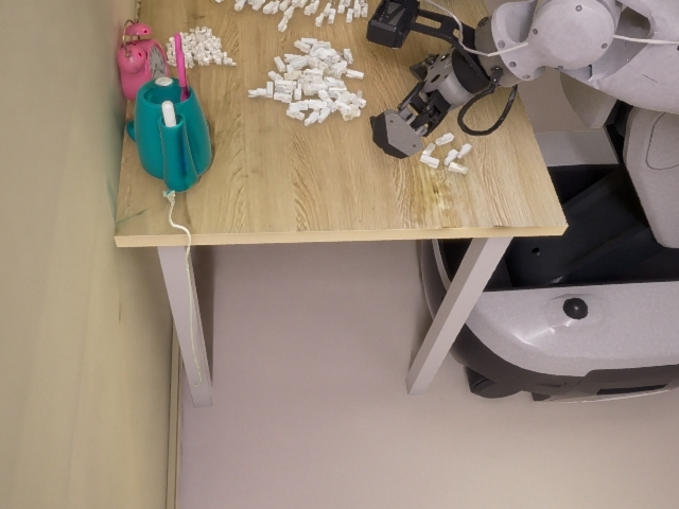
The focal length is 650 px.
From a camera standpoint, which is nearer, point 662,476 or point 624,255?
point 624,255

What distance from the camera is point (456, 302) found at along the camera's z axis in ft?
3.764

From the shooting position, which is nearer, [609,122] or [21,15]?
[21,15]

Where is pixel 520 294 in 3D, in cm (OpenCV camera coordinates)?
(36.0, 7.9, 129.9)

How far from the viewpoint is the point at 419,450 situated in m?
1.448

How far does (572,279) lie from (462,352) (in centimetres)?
28.9

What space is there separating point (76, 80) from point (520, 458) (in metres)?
1.224

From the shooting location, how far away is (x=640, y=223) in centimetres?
130.4

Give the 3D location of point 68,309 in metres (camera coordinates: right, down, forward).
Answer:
(-0.248, 0.050, 0.598)

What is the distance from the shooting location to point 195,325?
1121mm

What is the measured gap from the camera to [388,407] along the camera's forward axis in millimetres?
1495

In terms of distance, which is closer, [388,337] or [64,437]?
[64,437]

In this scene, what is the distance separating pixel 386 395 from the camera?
1.512 metres

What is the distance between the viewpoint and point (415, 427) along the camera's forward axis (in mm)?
1475

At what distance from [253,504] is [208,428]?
0.620ft

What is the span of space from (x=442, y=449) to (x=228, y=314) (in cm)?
59.2

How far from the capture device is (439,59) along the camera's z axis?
0.744 meters
